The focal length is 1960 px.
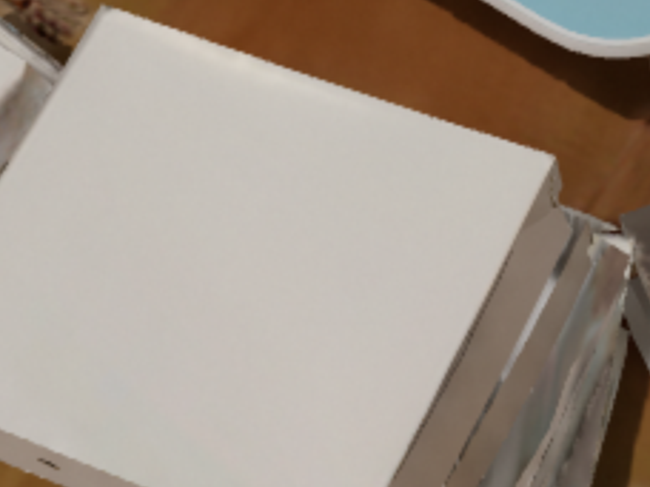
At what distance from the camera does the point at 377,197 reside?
28.95 inches

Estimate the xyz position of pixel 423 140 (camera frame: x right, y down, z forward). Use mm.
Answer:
(37, -39, 744)

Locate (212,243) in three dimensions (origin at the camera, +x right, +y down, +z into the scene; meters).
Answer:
(-0.042, 0.000, 0.737)

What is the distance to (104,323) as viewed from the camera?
72.9 cm

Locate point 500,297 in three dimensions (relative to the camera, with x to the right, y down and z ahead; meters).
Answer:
(0.065, 0.020, 0.723)

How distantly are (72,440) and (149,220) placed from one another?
0.090m

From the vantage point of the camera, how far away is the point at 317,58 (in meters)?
1.237

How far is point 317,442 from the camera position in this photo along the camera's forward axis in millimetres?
691

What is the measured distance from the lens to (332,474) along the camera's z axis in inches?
26.93

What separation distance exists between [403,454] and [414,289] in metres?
0.065

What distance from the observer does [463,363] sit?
2.312 ft

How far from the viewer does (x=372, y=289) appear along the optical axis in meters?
0.717

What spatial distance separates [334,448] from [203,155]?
0.442 ft

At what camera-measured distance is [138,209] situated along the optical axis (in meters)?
0.749

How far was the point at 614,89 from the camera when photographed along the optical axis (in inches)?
47.26
